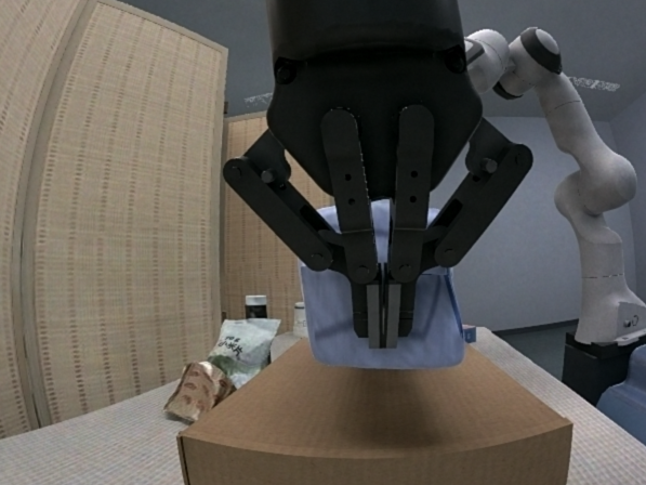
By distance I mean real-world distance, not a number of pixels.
point-to-point distance the spot at pixel column 359, row 22–the spot at pixel column 24, row 181:
68 cm
the spot at pixel column 334, row 219 distance from the spot at pixel column 240, row 335:
42 cm
the spot at pixel column 240, row 335 range from camera:
53 cm
the spot at pixel column 528, row 380 depth (from camera):
42 cm
the spot at pixel column 24, row 181 observed depth:
40 cm
more remote of the spot at pixel column 477, row 208 and the spot at pixel column 359, row 22:
the spot at pixel column 477, row 208
